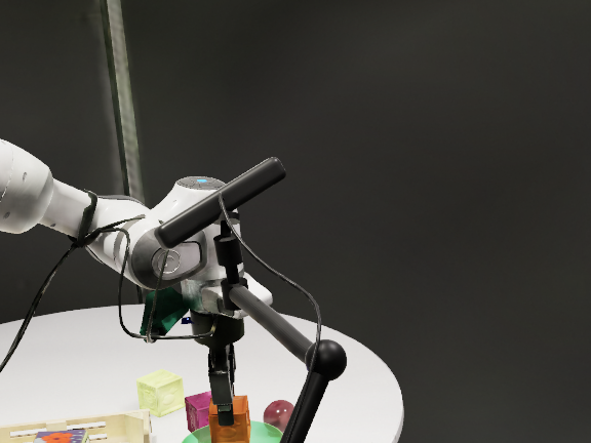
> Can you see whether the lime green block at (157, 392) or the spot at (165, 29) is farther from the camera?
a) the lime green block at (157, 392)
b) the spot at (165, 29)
b
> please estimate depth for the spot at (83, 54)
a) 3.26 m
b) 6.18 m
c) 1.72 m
a
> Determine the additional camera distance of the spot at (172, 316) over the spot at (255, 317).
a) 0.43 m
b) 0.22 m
a
